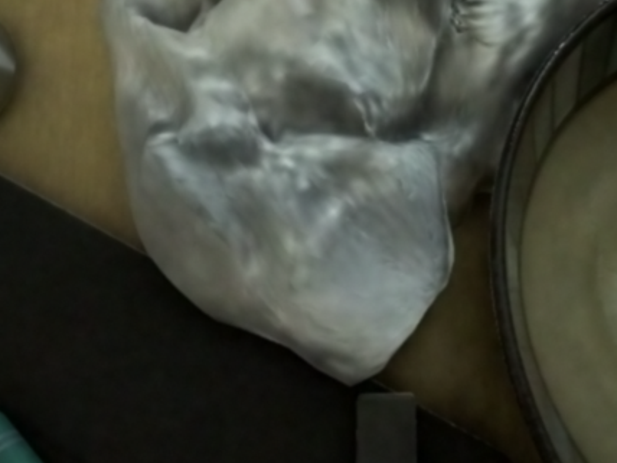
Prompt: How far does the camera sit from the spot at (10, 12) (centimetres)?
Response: 20.9 cm

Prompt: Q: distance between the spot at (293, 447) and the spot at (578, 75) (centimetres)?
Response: 14.4 cm

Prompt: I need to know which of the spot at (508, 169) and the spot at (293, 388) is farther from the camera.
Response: The spot at (293, 388)

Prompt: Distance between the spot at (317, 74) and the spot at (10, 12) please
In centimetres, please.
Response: 17.4 cm

